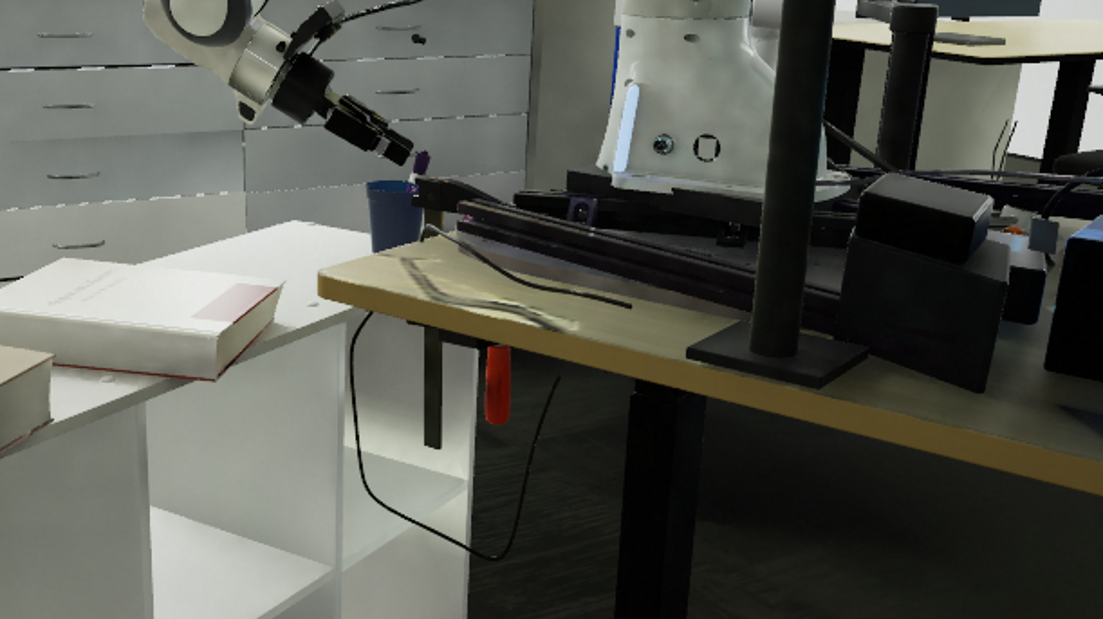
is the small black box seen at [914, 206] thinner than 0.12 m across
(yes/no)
yes
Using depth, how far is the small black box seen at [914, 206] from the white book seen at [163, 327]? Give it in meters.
0.639 m
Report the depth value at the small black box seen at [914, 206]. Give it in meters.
0.808 m
